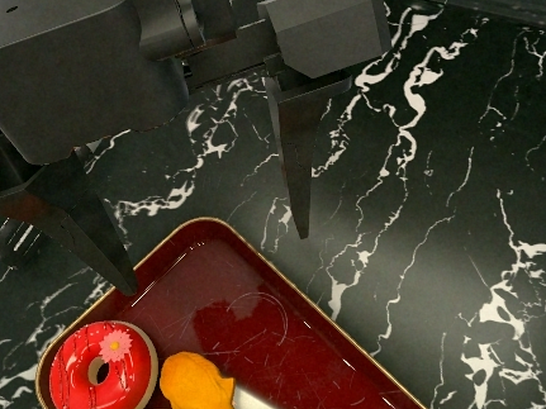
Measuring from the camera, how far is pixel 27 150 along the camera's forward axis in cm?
12.3

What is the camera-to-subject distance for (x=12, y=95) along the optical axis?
111 millimetres

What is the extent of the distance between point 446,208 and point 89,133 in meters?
0.274

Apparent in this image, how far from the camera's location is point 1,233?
0.346 meters

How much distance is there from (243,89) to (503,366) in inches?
11.49

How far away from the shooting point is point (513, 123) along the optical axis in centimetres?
35.7

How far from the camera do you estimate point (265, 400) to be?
295 mm

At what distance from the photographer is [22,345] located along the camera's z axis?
13.66 inches

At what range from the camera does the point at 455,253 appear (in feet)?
1.049

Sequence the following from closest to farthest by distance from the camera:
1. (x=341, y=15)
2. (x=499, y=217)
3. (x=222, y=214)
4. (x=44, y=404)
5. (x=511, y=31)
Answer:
(x=341, y=15), (x=44, y=404), (x=499, y=217), (x=222, y=214), (x=511, y=31)

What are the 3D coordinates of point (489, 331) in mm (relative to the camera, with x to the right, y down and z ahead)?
(134, 79, 293)

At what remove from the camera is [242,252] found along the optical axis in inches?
13.27

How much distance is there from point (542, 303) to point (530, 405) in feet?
0.206

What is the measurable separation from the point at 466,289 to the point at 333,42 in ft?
0.688

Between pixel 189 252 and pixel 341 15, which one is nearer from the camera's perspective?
pixel 341 15

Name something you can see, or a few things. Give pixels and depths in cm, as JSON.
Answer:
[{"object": "orange pastry", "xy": [184, 386], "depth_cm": 29.1}, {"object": "red round pastry", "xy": [70, 364], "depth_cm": 29.9}]

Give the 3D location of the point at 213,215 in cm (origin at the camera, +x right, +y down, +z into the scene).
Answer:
(-4.6, 0.9, 36.8)

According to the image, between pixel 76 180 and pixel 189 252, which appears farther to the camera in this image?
pixel 189 252
